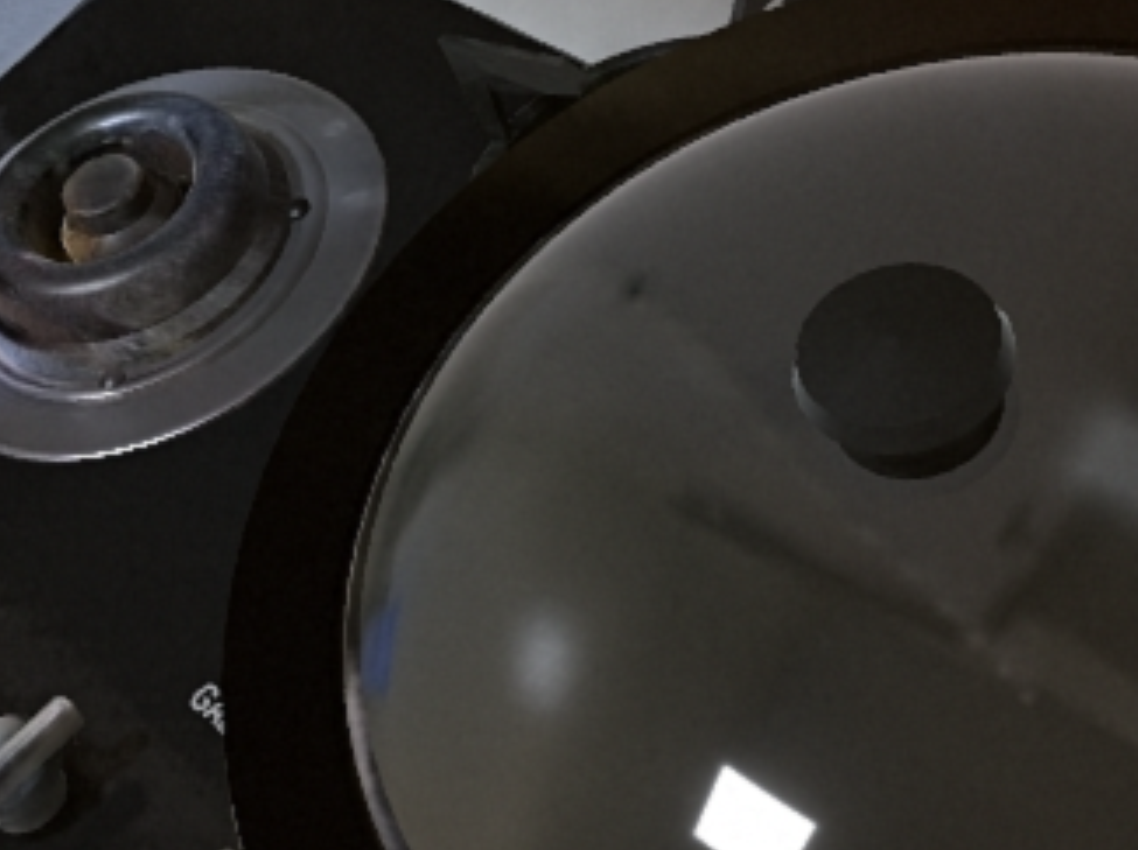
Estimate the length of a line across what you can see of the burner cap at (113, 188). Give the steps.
Real size ≈ 3.5 cm
Opposite edges: (75, 227), (138, 164)
Size in the image = √((138 − 75)² + (227 − 164)²) = 89 px
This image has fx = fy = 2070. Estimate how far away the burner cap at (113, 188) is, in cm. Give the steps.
Depth = focal length × real size / size in the image = 2070 × 3.5 / 89 = 81.4 cm
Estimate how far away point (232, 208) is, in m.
0.791
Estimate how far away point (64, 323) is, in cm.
78.2
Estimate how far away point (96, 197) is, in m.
0.804
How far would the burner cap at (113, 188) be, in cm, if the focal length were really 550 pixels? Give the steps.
Depth = focal length × real size / size in the image = 550 × 3.5 / 89 = 21.6 cm
